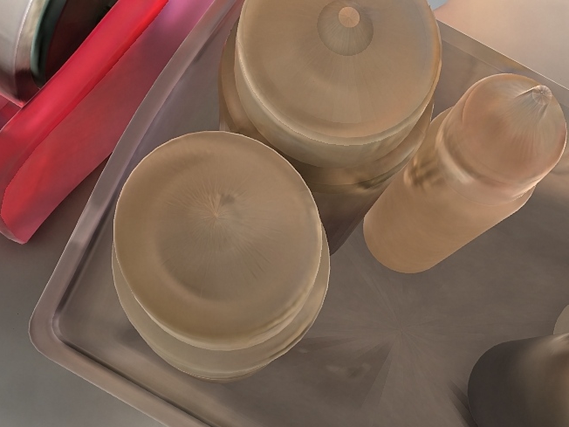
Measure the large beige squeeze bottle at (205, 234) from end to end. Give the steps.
True size ≈ 6.5 cm
Edge pixels: (149, 153), (286, 351)
Apparent size = √((286 - 149)² + (351 - 153)²) = 241 px
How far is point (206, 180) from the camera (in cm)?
18.9
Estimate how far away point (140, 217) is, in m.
0.19
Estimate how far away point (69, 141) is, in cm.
33.4
